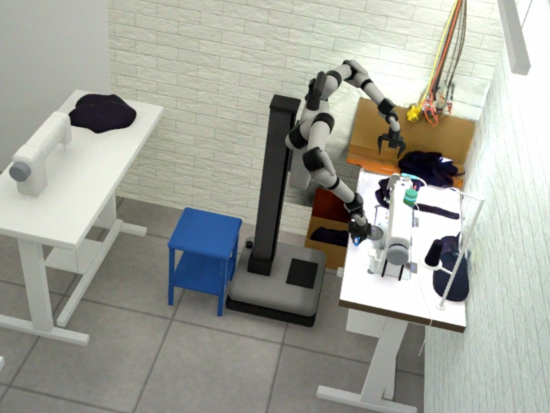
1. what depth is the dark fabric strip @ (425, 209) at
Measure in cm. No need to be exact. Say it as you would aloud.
Three hundred twenty-nine centimetres
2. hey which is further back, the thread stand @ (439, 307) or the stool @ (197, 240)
The stool
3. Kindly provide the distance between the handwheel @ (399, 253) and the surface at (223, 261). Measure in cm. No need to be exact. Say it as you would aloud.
Ninety-eight centimetres
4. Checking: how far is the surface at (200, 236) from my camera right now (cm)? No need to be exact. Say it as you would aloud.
Three hundred forty centimetres
